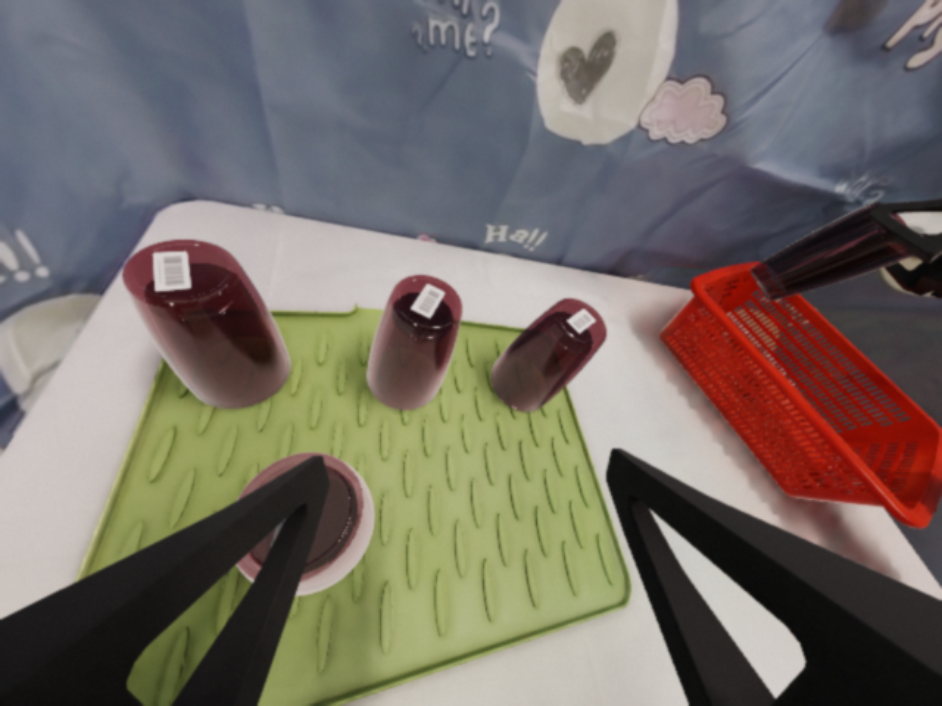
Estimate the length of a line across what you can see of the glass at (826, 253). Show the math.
Actual size ≈ 7.1 cm
Edges: (816, 230), (840, 282)
Size in the image = √((840 - 816)² + (282 - 230)²) = 57 px
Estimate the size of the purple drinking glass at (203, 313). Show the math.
Actual size ≈ 13.0 cm
Edges: (161, 242), (257, 402)
Size in the image = √((257 - 161)² + (402 - 242)²) = 187 px
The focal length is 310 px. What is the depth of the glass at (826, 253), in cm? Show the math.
Depth = focal length × actual size / size in the image = 310 × 7.1 / 57 = 38.6 cm
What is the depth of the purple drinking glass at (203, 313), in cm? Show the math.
Depth = focal length × actual size / size in the image = 310 × 13.0 / 187 = 21.6 cm
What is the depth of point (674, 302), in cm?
59.5
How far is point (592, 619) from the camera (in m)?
0.268
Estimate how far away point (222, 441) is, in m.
0.248
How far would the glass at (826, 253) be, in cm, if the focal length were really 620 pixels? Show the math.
Depth = focal length × actual size / size in the image = 620 × 7.1 / 57 = 77.2 cm
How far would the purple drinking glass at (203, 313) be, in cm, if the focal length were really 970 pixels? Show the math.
Depth = focal length × actual size / size in the image = 970 × 13.0 / 187 = 67.4 cm
